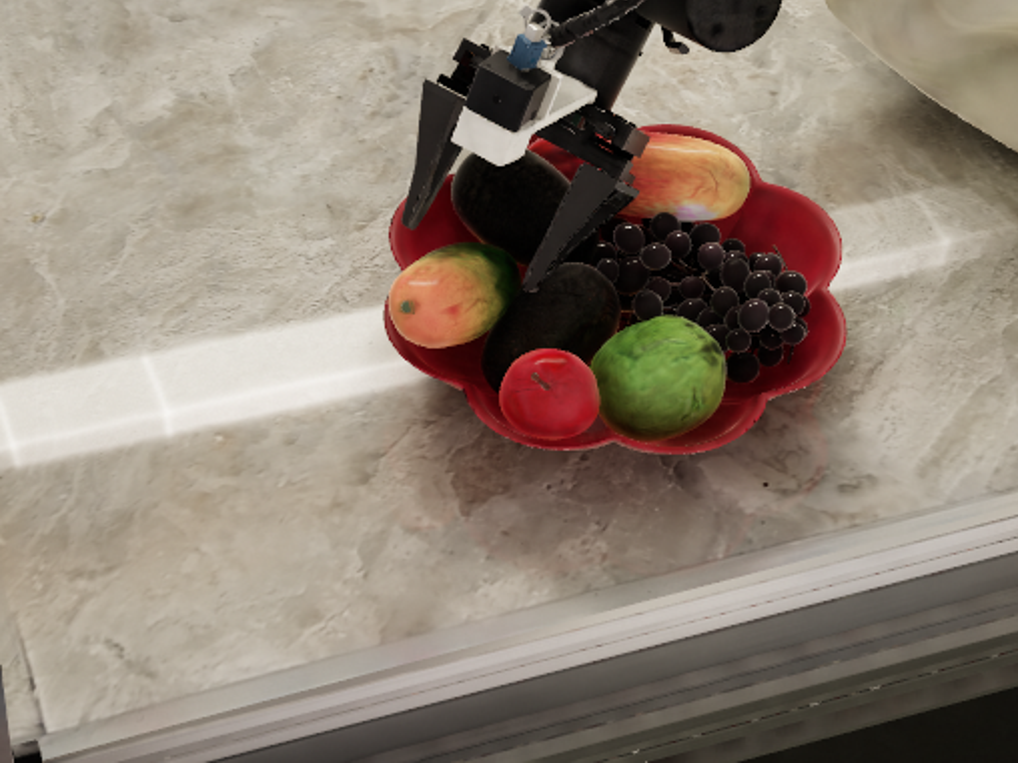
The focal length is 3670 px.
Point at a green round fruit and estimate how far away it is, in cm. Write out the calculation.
Position in the image: (648, 365)
Edges: (640, 322), (678, 436)
Apparent size = √((678 - 640)² + (436 - 322)²) = 120 px
Physical size ≈ 6.3 cm
Depth = focal length · physical size / apparent size = 3670 · 6.3 / 120 = 192.7 cm
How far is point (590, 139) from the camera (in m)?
1.891
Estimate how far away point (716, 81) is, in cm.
215.7
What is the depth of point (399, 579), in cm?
188.4
